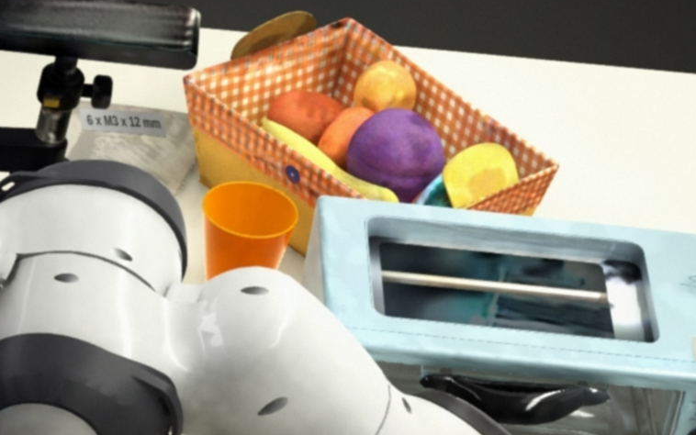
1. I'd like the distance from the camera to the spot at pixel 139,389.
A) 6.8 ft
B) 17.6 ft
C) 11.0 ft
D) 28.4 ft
A
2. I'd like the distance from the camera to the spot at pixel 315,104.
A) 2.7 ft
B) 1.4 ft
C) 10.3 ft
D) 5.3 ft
C
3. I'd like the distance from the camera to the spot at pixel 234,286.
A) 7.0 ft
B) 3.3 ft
A
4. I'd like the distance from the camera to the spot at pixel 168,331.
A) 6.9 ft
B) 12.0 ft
A
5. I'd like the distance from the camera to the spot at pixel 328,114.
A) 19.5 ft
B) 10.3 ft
B
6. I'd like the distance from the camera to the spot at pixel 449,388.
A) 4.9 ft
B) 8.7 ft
B
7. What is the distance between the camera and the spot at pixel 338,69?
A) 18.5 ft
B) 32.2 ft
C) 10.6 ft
C
